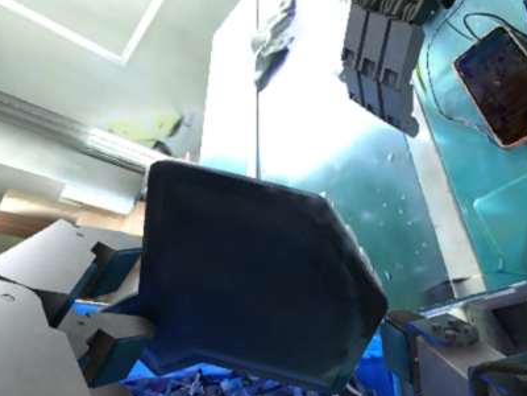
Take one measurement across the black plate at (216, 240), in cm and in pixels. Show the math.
Real size ≈ 12.4 cm
Edge pixels: (143, 230), (364, 352)
Size in pixels = sqrt((364 - 143)^2 + (352 - 230)^2) = 252 px
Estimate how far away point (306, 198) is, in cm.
14.5
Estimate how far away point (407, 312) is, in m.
0.17
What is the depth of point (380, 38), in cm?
36.3
